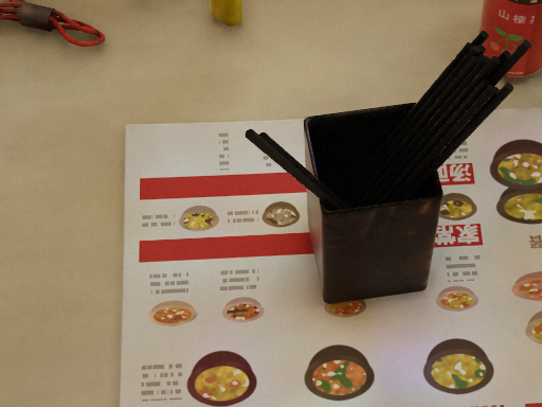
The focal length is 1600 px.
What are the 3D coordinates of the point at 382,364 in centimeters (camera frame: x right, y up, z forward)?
(8.3, -11.9, 118.7)

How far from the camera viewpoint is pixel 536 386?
1173mm

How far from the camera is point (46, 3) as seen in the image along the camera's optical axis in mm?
1399

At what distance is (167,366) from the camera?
1191 mm

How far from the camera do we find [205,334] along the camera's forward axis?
1.205 m

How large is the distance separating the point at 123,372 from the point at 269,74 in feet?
0.993

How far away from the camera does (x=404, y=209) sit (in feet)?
3.665

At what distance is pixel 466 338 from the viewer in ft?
3.927

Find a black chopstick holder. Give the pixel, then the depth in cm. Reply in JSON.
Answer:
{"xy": [393, 259], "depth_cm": 117.2}

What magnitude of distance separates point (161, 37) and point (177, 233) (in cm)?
20.4

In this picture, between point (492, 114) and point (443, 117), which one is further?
point (492, 114)

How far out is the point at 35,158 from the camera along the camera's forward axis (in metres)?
1.305

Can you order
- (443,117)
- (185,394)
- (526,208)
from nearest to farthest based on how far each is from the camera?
(443,117), (185,394), (526,208)

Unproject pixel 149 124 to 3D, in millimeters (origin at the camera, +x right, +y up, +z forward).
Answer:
(-100, 65, 1315)

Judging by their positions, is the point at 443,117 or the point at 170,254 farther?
the point at 170,254

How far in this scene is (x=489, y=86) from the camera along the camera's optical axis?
1.065m

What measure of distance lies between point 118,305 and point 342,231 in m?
0.201

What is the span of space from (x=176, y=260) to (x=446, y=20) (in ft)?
1.079
